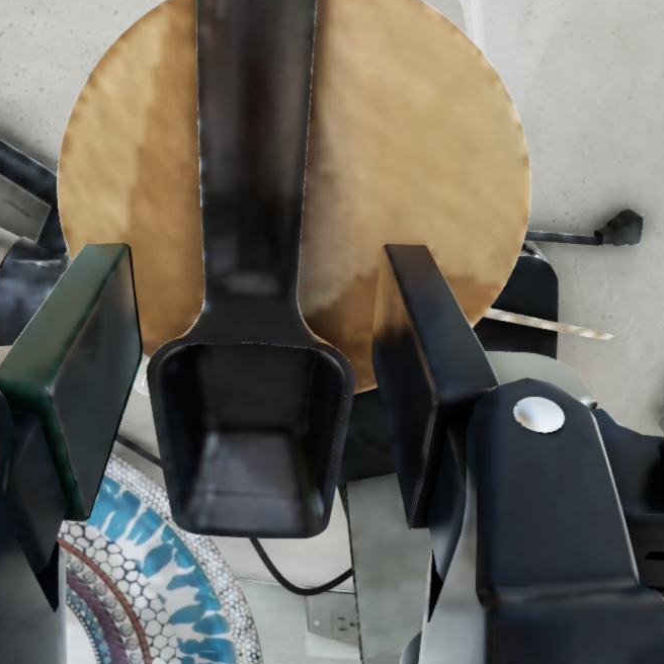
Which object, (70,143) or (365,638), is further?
(365,638)

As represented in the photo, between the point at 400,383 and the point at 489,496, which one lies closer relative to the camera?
the point at 489,496

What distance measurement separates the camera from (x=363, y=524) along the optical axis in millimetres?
413

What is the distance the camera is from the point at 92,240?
5.03 inches

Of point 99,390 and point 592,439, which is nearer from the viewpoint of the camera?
point 592,439

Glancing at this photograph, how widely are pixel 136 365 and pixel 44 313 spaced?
0.028m

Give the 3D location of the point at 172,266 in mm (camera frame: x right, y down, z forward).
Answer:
(-38, -15, 134)

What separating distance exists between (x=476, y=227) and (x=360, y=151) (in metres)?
0.034

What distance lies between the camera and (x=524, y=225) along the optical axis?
13.5 cm

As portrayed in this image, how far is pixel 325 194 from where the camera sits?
0.126 metres

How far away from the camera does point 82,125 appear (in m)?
0.111

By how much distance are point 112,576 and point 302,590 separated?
0.507 ft

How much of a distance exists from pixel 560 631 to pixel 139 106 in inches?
4.59

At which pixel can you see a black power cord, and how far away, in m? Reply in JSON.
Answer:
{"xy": [615, 235], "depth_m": 0.359}

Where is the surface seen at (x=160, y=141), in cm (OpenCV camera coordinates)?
(-3.7, -4.0, 11.5)

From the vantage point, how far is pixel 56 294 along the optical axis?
2.68 inches

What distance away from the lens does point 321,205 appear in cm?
12.7

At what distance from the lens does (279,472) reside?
15.0cm
